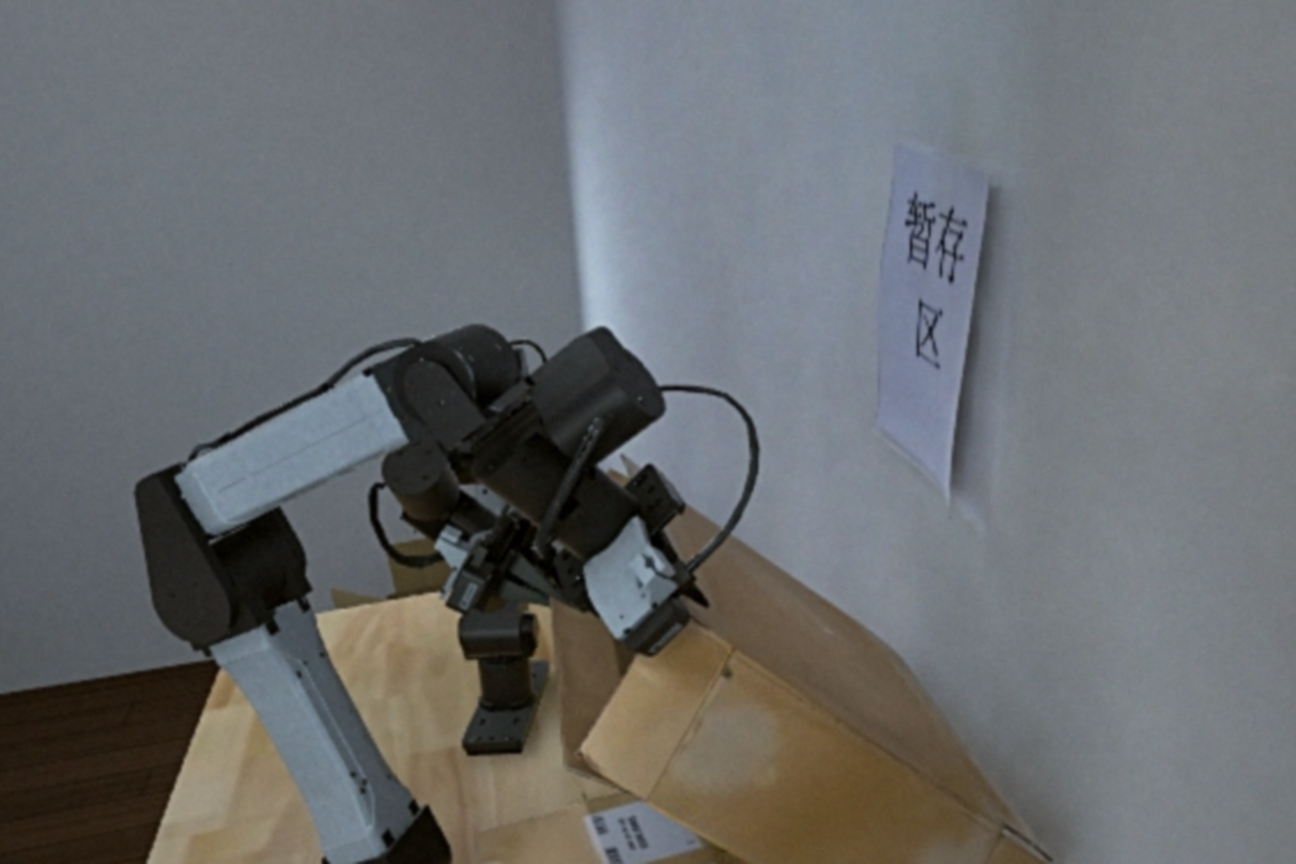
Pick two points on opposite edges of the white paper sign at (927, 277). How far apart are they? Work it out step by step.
Physical size ≈ 31.4 cm
Opposite edges: (906, 457), (942, 158)
Size in the image = sqrt((942 - 906)^2 + (457 - 158)^2) = 301 px
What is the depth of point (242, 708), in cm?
136.0
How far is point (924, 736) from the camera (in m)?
0.92
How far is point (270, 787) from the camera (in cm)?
118.4
